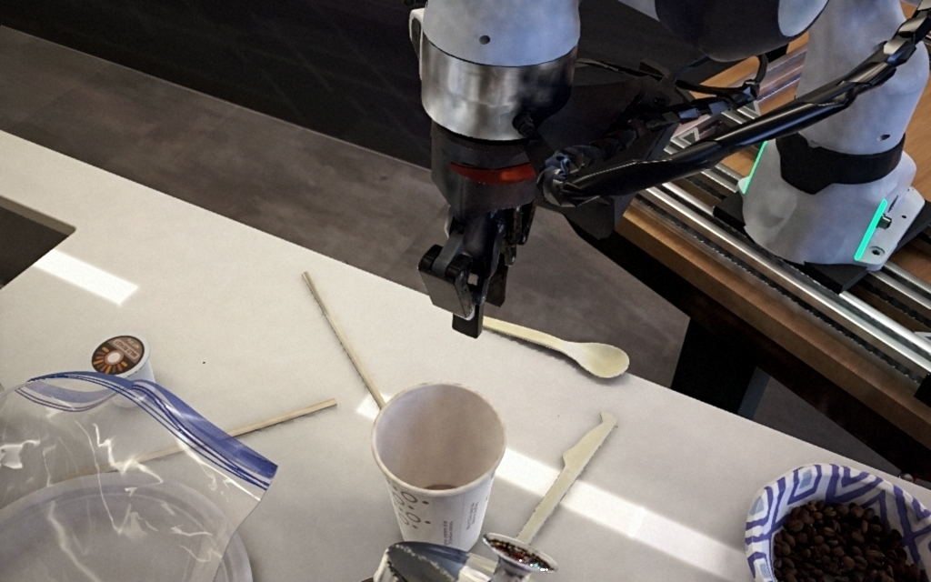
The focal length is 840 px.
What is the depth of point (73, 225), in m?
0.86
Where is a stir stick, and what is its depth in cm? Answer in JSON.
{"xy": [333, 324], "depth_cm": 76.6}
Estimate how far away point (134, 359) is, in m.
0.68
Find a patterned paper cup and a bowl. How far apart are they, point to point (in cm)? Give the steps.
Patterned paper cup: pixel (456, 445), depth ≈ 61.4 cm
Bowl: pixel (759, 517), depth ≈ 59.6 cm
Difference across the image ≈ 22.0 cm
Depth difference = 61.4 - 59.6 = 1.8 cm
Straight-line distance = sqrt(difference across the image^2 + depth difference^2) = sqrt(22.0^2 + 1.8^2) = 22.1 cm
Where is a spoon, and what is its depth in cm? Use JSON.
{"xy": [602, 363], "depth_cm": 74.0}
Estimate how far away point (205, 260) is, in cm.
82.7
